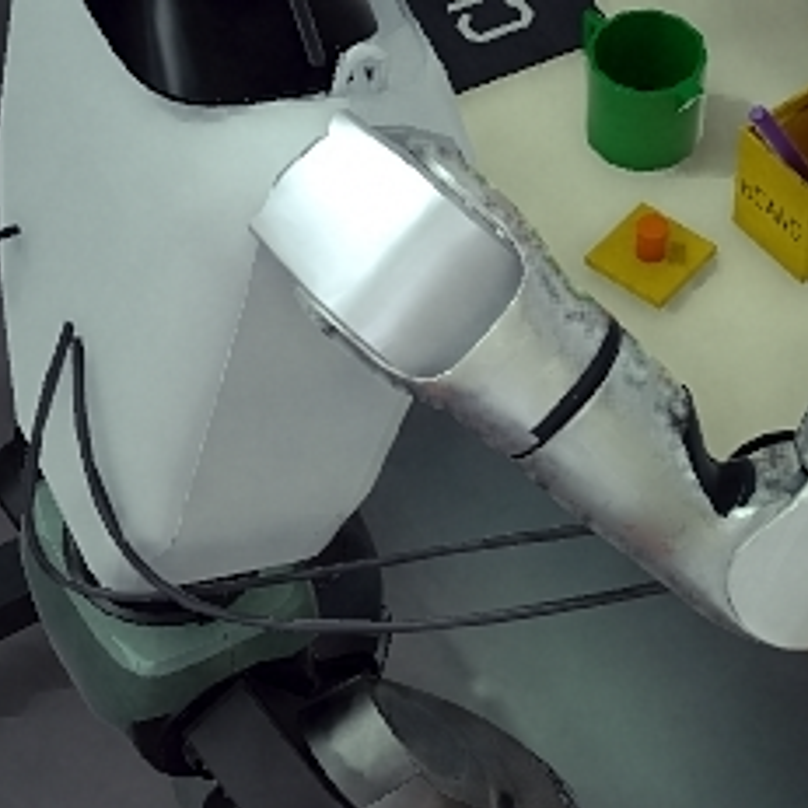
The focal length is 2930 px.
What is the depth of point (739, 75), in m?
1.501
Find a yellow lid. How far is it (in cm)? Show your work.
Position in the image: (645, 264)
Endpoints: (610, 231), (690, 279)
Size in the image = √((690 − 610)² + (279 − 231)²) = 93 px
Physical size ≈ 4.7 cm
Depth = focal length × physical size ÷ size in the image = 2930 × 4.7 ÷ 93 = 148.1 cm
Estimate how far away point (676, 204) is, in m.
1.451
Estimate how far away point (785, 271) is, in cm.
142.9
